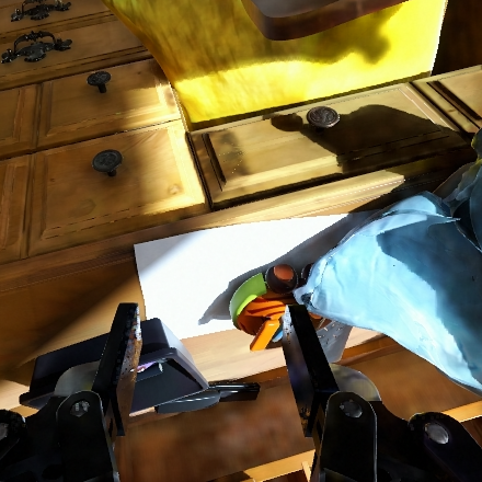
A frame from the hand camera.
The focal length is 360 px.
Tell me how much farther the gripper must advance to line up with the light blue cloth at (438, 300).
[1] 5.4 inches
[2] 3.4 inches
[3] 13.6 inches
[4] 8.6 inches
1
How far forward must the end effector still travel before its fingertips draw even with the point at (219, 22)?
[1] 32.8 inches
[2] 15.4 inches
2
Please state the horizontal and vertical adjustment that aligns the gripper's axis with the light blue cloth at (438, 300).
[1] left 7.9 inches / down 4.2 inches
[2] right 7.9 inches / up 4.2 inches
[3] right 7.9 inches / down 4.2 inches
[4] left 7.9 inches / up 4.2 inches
3
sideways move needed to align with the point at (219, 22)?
Right 0.8 inches
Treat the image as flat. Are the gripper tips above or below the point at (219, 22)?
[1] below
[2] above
1
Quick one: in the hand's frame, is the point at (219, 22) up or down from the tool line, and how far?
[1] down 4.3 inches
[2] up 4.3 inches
2
